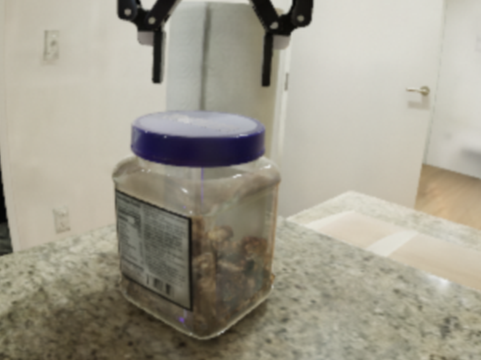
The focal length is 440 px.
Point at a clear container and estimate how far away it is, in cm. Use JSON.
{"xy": [163, 237], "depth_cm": 33.2}
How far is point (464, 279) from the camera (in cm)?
65.2
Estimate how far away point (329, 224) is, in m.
0.825
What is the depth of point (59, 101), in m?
1.552
